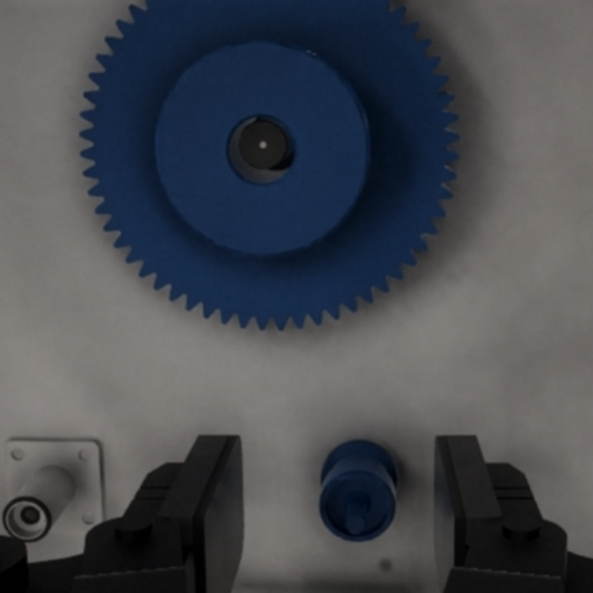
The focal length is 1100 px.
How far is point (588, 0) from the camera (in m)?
0.185
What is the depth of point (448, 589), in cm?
11.7
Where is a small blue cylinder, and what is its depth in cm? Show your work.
Location: (365, 504)
Edge pixels: (356, 542), (361, 439)
Span in the image = sqrt((361 - 356)^2 + (542 - 439)^2) = 103 px
Physical span: about 1.9 cm
Distance from the camera = focal length * physical span / span in the image = 1100 * 1.9 / 103 = 20.3 cm
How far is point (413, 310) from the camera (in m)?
0.197
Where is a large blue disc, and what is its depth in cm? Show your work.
Location: (335, 256)
Edge pixels: (93, 165), (447, 165)
Span in the image = 447 - 93 = 354 px
Physical span: about 5.8 cm
Distance from the camera = focal length * physical span / span in the image = 1100 * 5.8 / 354 = 18.0 cm
